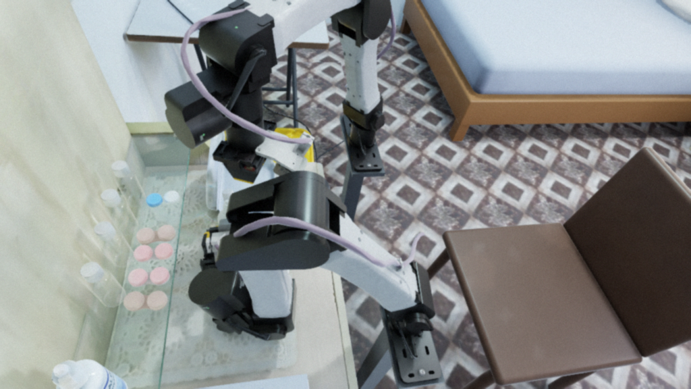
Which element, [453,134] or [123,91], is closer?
[123,91]

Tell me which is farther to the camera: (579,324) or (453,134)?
(453,134)

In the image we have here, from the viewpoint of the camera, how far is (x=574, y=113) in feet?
6.61

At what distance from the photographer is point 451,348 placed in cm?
135.2

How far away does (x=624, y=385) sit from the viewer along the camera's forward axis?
4.407 ft

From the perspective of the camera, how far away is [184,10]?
1193mm

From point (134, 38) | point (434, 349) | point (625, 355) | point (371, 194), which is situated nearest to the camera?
point (434, 349)

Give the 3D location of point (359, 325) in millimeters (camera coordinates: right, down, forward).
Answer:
(50, 478, 1362)

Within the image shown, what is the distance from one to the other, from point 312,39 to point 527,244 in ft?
3.03

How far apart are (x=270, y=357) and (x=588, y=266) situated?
998 millimetres

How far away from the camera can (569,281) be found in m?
1.09

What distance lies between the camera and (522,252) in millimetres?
1133

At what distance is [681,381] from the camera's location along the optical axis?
1.38 m

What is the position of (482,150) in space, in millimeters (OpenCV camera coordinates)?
(743, -237, 2036)

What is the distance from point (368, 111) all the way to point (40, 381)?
26.51 inches

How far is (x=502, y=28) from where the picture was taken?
6.290 feet

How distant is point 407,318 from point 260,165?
12.53 inches

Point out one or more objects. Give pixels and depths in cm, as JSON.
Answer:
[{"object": "chair", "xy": [544, 310], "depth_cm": 102.1}, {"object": "travel bottle", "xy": [119, 219], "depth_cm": 59.2}]
